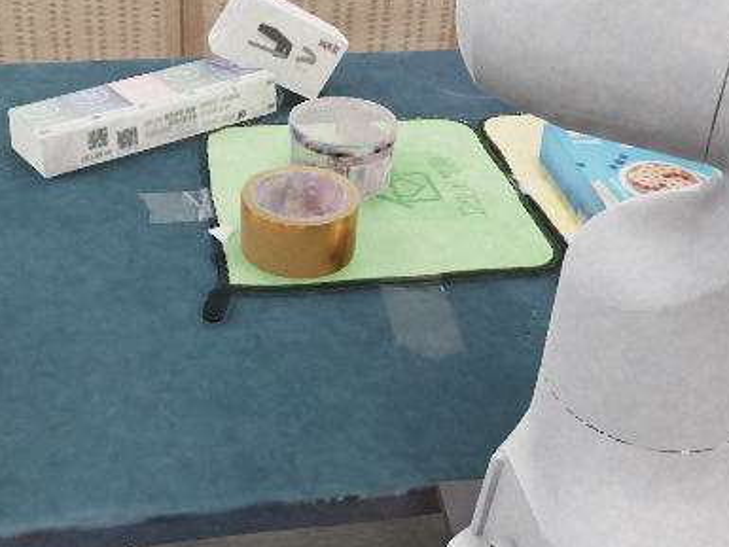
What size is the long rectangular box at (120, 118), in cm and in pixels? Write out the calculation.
Actual size ≈ 28.3 cm
Endpoints: (13, 147), (274, 78)
Apparent size = √((274 − 13)² + (147 − 78)²) = 270 px
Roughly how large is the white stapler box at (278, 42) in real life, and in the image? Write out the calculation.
Actual size ≈ 13.7 cm
Endpoints: (221, 11), (331, 71)
Apparent size = √((331 − 221)² + (71 − 11)²) = 125 px
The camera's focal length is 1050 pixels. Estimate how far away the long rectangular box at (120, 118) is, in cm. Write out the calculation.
Distance from the camera = focal length × actual size ÷ apparent size = 1050 × 28.3 ÷ 270 = 110.1 cm
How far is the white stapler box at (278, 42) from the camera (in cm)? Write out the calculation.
Distance from the camera = focal length × actual size ÷ apparent size = 1050 × 13.7 ÷ 125 = 115.1 cm
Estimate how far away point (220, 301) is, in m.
0.84
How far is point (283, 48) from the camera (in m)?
1.13
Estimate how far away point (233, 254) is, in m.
0.90
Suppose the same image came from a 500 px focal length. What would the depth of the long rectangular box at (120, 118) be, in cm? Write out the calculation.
Distance from the camera = focal length × actual size ÷ apparent size = 500 × 28.3 ÷ 270 = 52.4 cm
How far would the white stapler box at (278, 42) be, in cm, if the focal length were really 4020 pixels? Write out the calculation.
Distance from the camera = focal length × actual size ÷ apparent size = 4020 × 13.7 ÷ 125 = 440.6 cm
